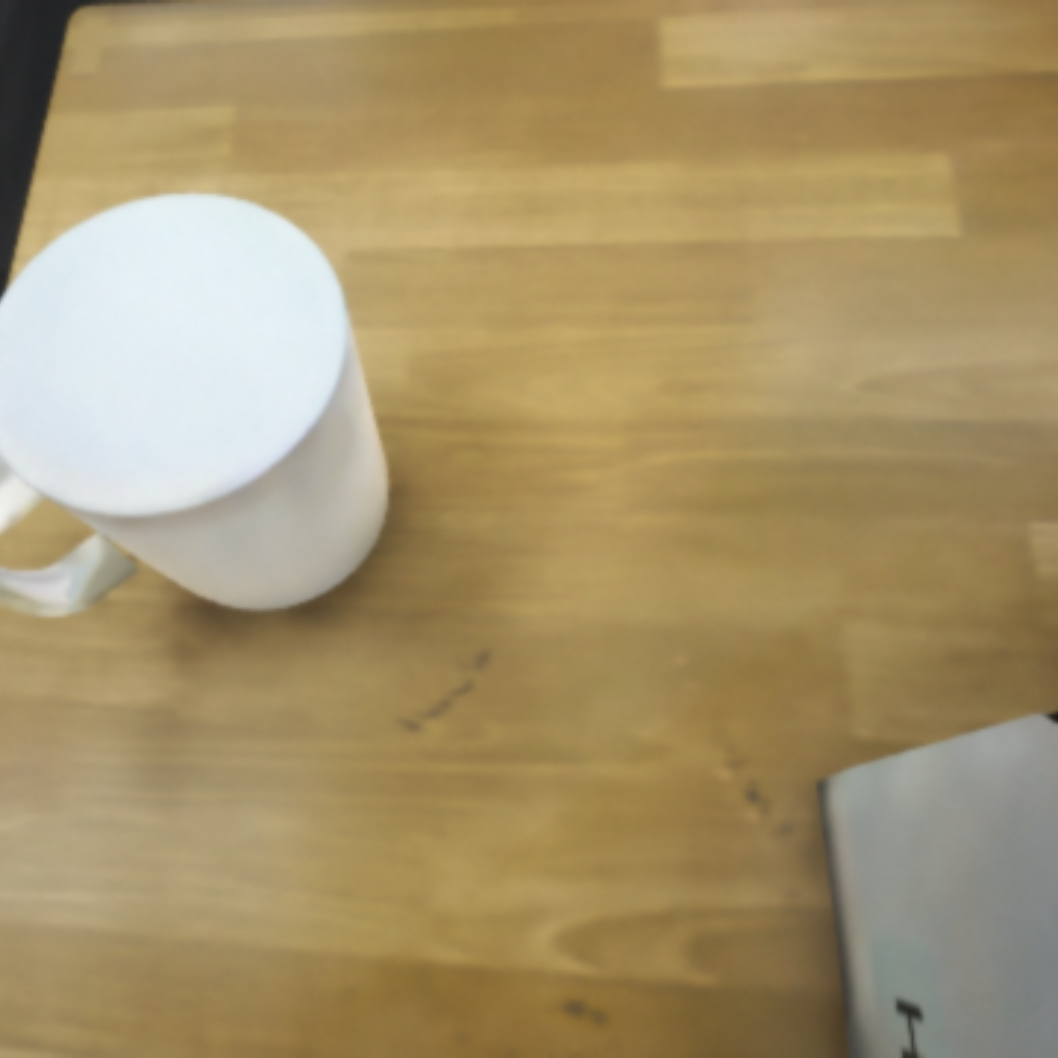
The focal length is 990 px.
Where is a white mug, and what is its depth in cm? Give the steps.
Position in the image: (180, 324)
Opposite edges: (140, 199), (151, 567)
Size in pixels = √((151 − 140)² + (567 − 199)²) = 368 px
Physical size ≈ 7.5 cm
Depth = focal length × physical size ÷ size in pixels = 990 × 7.5 ÷ 368 = 20.2 cm
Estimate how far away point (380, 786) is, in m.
0.24
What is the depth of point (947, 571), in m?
0.24
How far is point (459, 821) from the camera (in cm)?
23.2
